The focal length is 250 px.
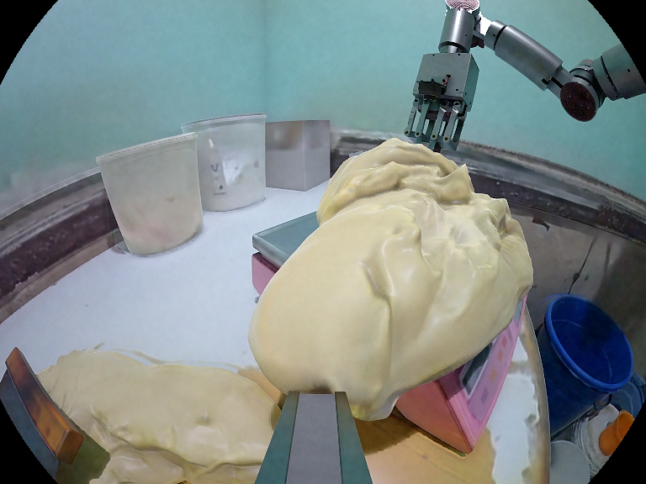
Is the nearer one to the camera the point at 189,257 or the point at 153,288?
the point at 153,288

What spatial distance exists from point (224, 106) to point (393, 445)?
1024 millimetres

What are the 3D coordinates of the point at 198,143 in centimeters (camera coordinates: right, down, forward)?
(-33.4, -26.4, 56.8)

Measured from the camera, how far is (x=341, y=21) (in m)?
0.685

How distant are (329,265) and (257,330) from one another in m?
0.045

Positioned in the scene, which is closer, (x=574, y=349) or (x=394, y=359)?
(x=394, y=359)

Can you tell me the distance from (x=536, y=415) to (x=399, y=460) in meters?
0.168

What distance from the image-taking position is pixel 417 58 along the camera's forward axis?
0.652m

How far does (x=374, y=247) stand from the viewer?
0.366ft

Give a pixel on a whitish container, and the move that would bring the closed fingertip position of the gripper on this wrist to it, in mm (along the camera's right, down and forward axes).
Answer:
(156,210), offset (-336, -132, 343)

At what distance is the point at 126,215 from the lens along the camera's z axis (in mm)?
401

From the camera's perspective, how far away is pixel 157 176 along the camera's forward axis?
398 millimetres

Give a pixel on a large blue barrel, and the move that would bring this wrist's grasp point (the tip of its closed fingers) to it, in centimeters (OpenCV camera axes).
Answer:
(578, 341), offset (119.2, 39.7, 55.9)

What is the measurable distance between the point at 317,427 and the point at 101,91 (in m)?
0.780

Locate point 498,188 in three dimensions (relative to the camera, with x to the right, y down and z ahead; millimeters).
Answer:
(630, -192, 720)

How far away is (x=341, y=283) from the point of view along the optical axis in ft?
0.340

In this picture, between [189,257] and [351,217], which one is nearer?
[351,217]

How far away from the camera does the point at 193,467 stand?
4.83 inches

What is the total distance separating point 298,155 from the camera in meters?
0.781
